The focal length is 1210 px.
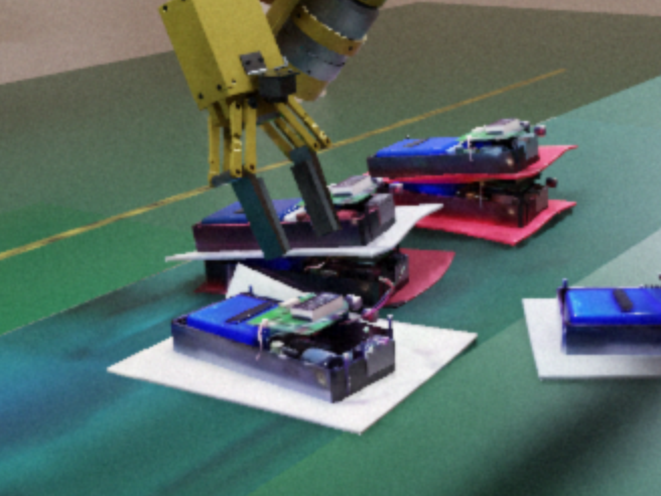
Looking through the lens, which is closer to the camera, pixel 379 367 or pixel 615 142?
pixel 379 367

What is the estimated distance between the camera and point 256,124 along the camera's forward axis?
41.04 inches

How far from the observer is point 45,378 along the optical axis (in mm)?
1083

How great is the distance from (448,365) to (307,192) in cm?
19.8

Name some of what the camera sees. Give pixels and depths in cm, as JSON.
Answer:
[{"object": "green circuit board", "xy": [281, 317], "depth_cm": 106.7}]

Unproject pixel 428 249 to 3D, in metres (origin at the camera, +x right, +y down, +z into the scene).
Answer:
(0.112, 0.001, 1.376)

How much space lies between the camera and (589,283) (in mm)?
1245

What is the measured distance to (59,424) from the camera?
0.99 meters

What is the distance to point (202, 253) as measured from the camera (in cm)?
128.1

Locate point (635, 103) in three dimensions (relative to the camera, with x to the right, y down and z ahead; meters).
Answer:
(0.538, -0.254, 2.099)

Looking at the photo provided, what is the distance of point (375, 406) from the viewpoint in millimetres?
984

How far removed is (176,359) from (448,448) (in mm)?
294

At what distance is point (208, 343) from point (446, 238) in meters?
0.42

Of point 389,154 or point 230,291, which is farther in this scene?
point 389,154

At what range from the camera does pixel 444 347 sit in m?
1.09

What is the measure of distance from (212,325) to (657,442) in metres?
0.41

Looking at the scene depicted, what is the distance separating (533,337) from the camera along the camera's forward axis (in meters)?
1.10
